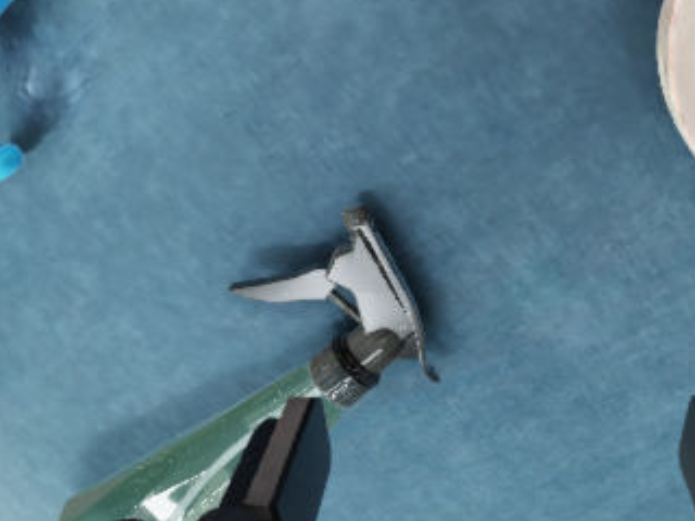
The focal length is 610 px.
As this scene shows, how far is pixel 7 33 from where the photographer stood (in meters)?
0.259

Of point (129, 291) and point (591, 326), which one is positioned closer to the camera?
point (591, 326)

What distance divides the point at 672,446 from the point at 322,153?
0.242 m

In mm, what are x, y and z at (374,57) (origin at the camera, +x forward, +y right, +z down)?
(236, 9, -82)

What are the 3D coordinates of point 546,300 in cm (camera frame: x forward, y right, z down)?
(26.6, 9.1, 1.8)

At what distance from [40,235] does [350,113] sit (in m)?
0.183

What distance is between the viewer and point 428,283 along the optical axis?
0.896ft

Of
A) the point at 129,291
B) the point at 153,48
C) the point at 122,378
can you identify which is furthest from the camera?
the point at 122,378

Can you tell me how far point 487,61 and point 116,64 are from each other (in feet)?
0.542

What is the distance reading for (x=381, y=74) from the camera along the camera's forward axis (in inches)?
9.40

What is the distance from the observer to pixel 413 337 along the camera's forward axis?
272 millimetres

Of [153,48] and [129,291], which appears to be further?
[129,291]

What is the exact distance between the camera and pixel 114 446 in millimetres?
357

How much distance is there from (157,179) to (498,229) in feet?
0.520

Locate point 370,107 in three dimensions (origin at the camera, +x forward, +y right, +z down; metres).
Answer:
(0.245, 0.008, -0.063)

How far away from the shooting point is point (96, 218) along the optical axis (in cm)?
29.1

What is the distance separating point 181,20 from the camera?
0.799 feet

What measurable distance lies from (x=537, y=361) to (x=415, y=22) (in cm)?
16.7

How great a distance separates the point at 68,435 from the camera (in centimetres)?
36.3

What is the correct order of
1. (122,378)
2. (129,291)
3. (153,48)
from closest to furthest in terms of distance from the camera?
(153,48)
(129,291)
(122,378)

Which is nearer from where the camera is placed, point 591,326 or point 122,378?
point 591,326

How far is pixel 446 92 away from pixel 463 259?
75mm

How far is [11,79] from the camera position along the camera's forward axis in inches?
10.57
